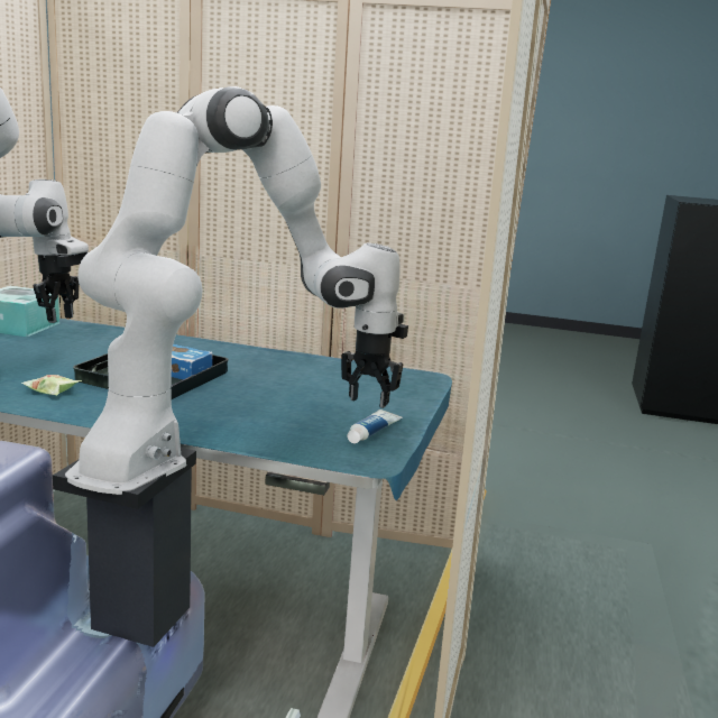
depth from camera for the pale green snack bag at x=56, y=381
Use m. Reply in plain English.
Depth: 1.81m.
For this photo, is the spot at x=343, y=287 or the black tray at x=182, y=384 closer to the camera? Reply in plain English.
Closer: the spot at x=343, y=287
depth of the spot at x=468, y=342
Use m. Reply in plain English.
About 2.43m from the camera.
Which is the closer of the two, the spot at x=28, y=93 or the spot at x=165, y=366? Reply in plain English.
The spot at x=165, y=366.
